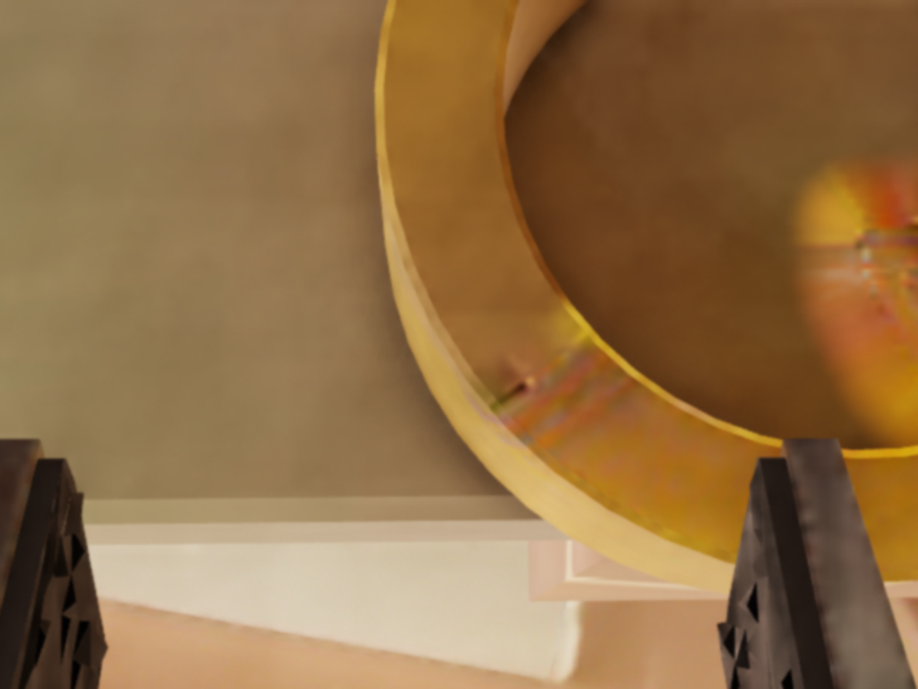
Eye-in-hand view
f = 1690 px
The straight-line distance between the gripper tips and the yellow roll at (675, 473) is 5.2 cm.
Taken left-right from the claw, the point at (733, 427) is located 3.3 cm to the right.
Along the tool axis, the point at (733, 427) sits beyond the tool tip by 3.9 cm.
